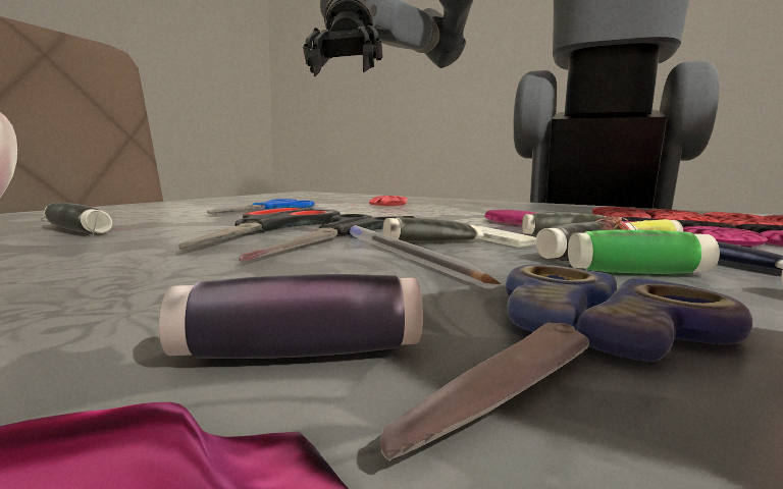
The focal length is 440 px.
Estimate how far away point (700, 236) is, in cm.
19.4
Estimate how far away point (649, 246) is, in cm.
19.0
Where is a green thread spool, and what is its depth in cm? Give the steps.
Location: (680, 246)
Opposite edges: (643, 230), (643, 272)
Size in the image = 272 - 230 = 42 px
Physical size ≈ 1.9 cm
Distance = focal length · physical size / size in the image = 440 · 1.9 / 42 = 19.9 cm
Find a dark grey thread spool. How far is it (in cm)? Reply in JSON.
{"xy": [74, 213], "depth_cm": 26.9}
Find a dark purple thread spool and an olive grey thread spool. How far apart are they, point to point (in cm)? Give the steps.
Dark purple thread spool: pixel (260, 327), depth ≈ 9.6 cm
Olive grey thread spool: pixel (441, 228), depth ≈ 26.3 cm
Offset in the image plane ≈ 6.5 cm
Depth offset = 26.3 - 9.6 = 16.7 cm
Total distance = √(offset in the image plane² + depth offset²) = √(6.5² + 16.7²) = 17.9 cm
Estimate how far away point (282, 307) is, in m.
0.097
